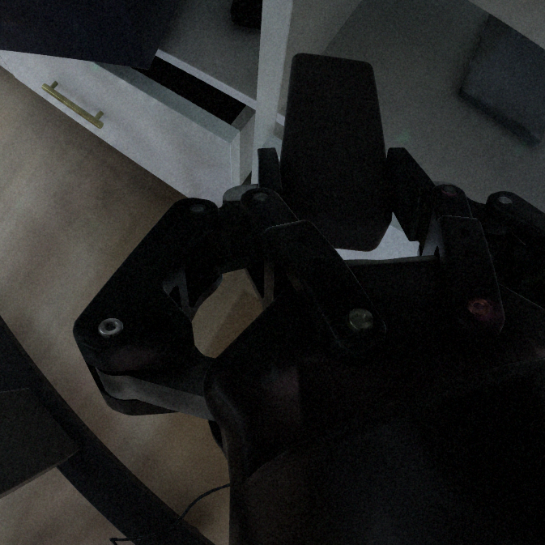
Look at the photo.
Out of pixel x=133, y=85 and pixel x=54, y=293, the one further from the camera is pixel x=54, y=293.
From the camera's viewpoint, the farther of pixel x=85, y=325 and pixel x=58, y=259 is pixel x=58, y=259.
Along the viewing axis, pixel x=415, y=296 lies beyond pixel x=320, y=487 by 4.7 centimeters.
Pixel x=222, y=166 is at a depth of 40.1 centimeters.
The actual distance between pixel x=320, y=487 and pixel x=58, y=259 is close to 74.5 centimeters.
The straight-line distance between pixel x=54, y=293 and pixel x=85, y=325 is 68.5 centimeters.
